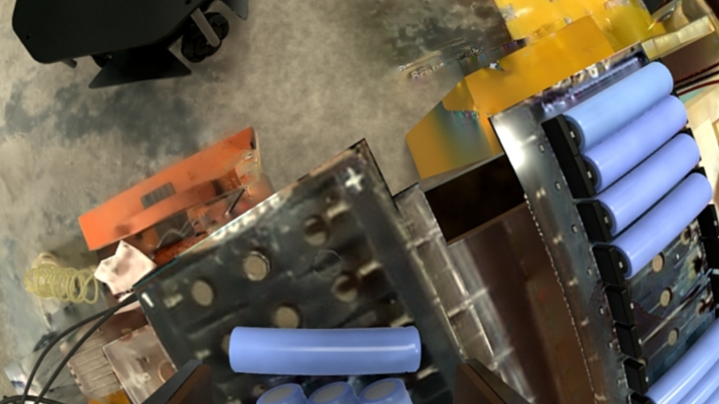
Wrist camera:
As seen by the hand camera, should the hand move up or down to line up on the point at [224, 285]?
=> Up.
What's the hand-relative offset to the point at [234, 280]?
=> 4 cm to the left / 3 cm up / 4 cm forward.
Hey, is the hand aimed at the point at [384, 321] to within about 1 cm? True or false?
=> False.
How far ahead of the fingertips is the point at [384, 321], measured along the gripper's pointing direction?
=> Around 4 cm.
